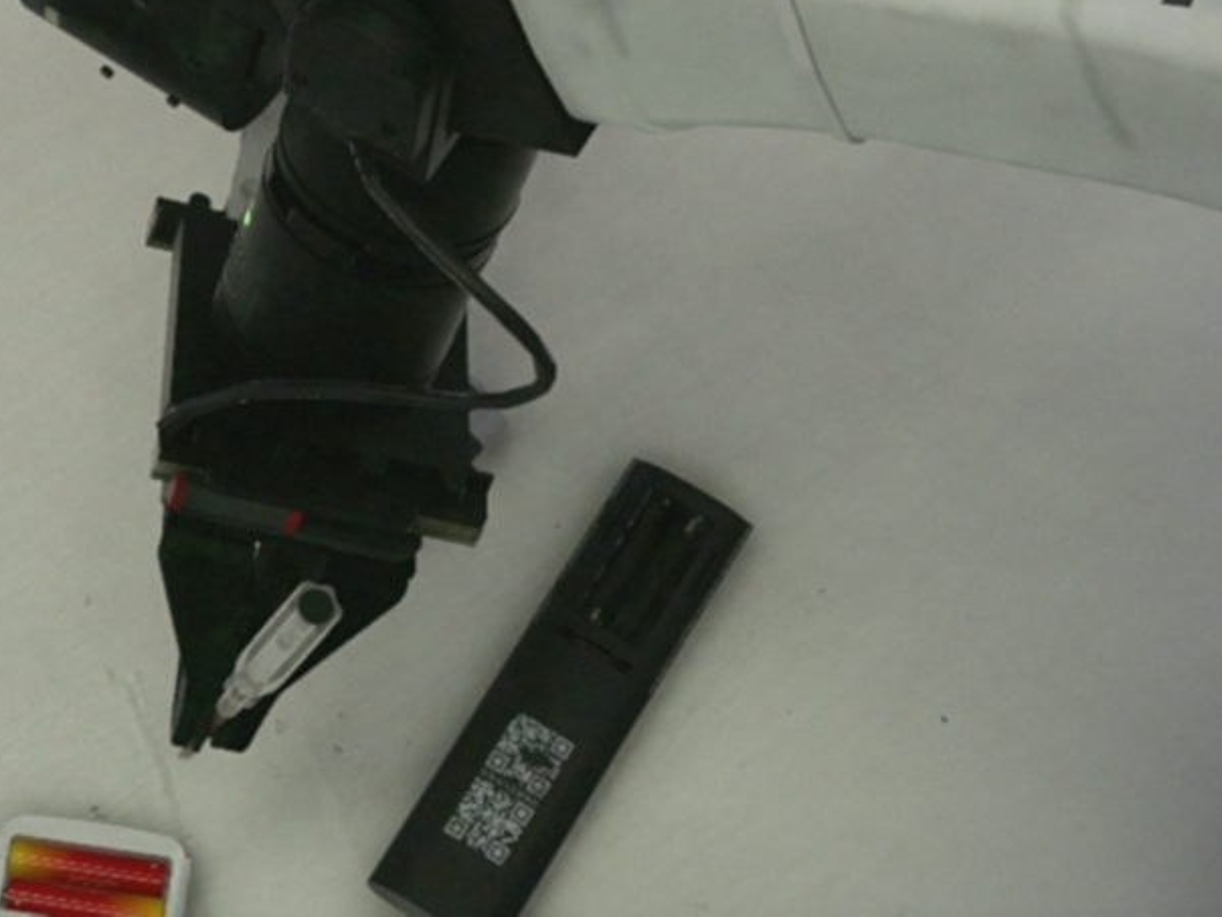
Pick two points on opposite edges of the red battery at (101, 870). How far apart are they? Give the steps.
True size ≈ 4.4 cm
Endpoints: (8, 857), (169, 881)
Size in pixels = √((169 − 8)² + (881 − 857)²) = 163 px
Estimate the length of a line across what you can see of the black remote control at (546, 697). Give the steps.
True size ≈ 4.1 cm
Endpoints: (499, 668), (622, 745)
Size in pixels = √((622 − 499)² + (745 − 668)²) = 145 px
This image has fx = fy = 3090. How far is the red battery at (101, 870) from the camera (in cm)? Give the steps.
Depth = focal length × true size ÷ size in pixels = 3090 × 4.4 ÷ 163 = 83.4 cm
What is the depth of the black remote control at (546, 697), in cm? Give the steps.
Depth = focal length × true size ÷ size in pixels = 3090 × 4.1 ÷ 145 = 87.4 cm
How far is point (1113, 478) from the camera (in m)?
0.920
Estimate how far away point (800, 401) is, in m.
0.927
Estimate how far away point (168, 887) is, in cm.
84.2
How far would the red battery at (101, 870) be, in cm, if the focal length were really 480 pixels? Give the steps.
Depth = focal length × true size ÷ size in pixels = 480 × 4.4 ÷ 163 = 13.0 cm
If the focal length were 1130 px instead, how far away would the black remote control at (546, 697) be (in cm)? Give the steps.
Depth = focal length × true size ÷ size in pixels = 1130 × 4.1 ÷ 145 = 32.0 cm
